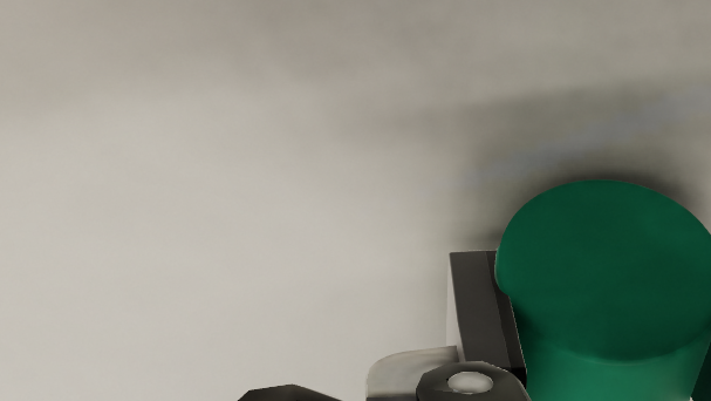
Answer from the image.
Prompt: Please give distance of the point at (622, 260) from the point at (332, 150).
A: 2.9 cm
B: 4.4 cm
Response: B

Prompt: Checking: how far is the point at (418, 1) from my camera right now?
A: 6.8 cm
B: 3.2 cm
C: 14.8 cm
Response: C

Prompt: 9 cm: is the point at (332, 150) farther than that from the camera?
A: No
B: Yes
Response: B

